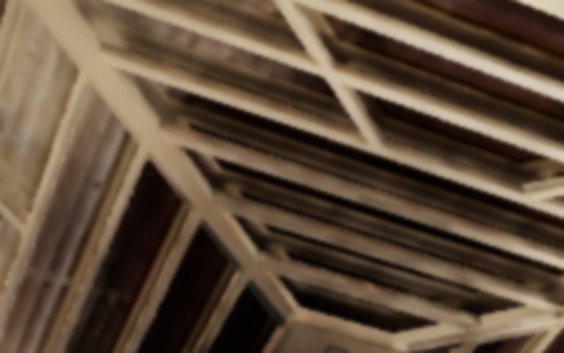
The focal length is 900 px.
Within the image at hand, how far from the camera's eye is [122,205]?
0.14m

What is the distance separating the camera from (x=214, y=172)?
14.4 centimetres

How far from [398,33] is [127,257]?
6.3cm

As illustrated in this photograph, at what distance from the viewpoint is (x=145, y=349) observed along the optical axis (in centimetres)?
16.8

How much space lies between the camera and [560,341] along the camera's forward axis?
0.17 metres

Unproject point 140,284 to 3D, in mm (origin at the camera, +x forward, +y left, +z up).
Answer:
(158, 25, -19)

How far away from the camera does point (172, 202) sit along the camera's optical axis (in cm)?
14.7

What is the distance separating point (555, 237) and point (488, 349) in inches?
1.12

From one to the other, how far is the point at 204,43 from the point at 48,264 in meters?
0.05

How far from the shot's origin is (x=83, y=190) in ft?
0.48

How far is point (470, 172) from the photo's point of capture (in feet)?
0.45

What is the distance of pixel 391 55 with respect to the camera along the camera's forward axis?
13.3 cm

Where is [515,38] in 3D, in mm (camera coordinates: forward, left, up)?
(132, -34, 20)

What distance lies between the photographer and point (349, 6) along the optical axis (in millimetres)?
120

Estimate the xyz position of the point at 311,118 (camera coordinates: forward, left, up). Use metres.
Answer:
(0.130, -0.004, 0.008)
